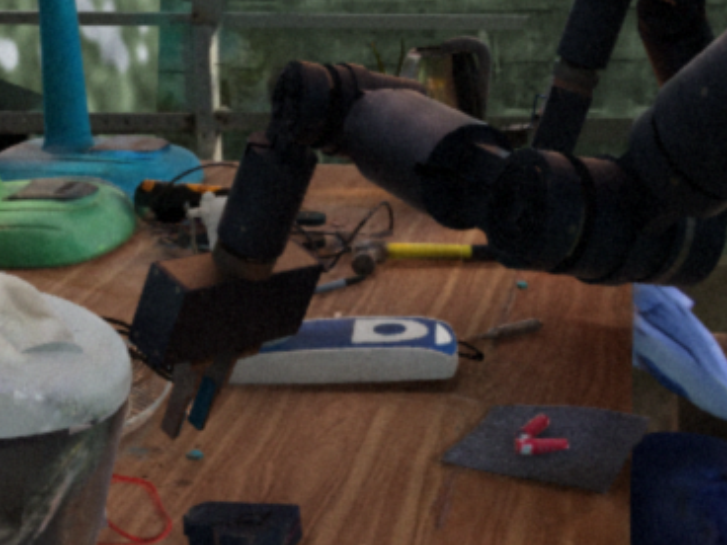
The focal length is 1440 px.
Depth check: is the spot at pixel [76, 58] in front of the spot at pixel [273, 105] from the camera's point of view? Answer in JSON.
Answer:
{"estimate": false}
What is the range offset of the spot at pixel [218, 330] behind the spot at pixel [532, 192] (centimetres)? No need to be exact. Answer in JSON.
Answer:
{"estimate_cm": 28}
Please report the distance between the lens and the grey cloth at [581, 468]. I need it in centimetres. No need to be exact. Answer in JSON.
Answer:
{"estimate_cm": 120}
Tell me how far into the scene the spot at pixel [486, 89] sits, measured from the camera. I need it in centimetres. No need to be exact. Answer in JSON.
Answer:
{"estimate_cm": 218}
camera to the spot at pixel [245, 158] longer than camera to the spot at pixel [447, 58]? Answer in JSON.
Answer:
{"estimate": false}
how far is the spot at pixel [486, 89] from the spot at pixel [218, 330] in real life
I need it in centimetres. No need to be exact. Answer in JSON.
Answer:
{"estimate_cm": 113}
